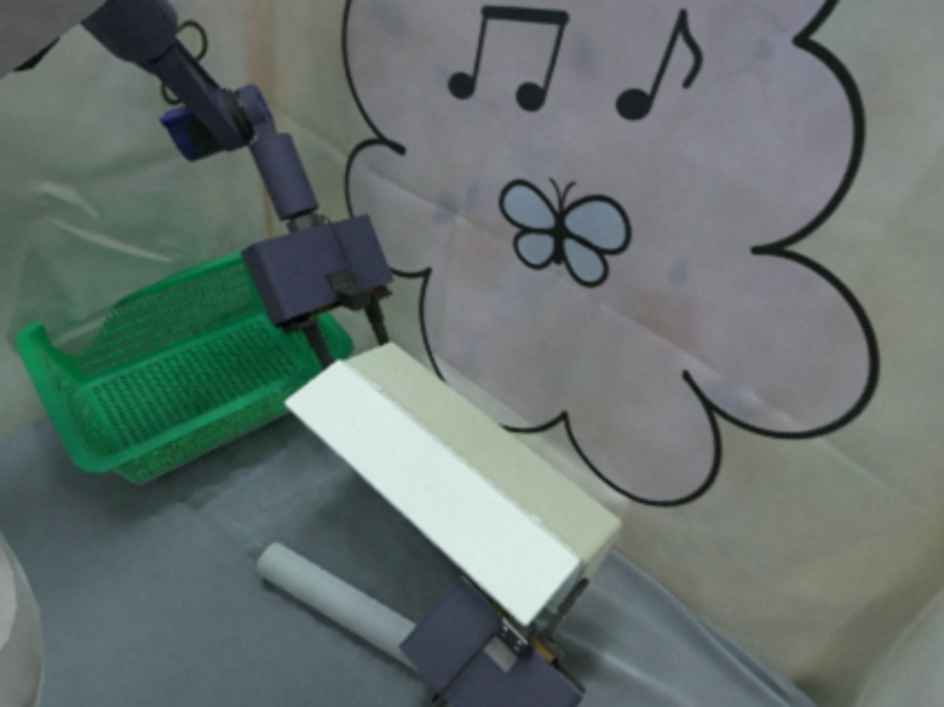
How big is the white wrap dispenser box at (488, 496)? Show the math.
Actual span ≈ 33.8 cm
Opposite edges: (340, 359), (579, 580)
Span in pixels = √((579 − 340)² + (580 − 359)²) = 326 px
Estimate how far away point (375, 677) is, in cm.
69.1
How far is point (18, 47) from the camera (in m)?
0.178
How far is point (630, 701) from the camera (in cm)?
71.0
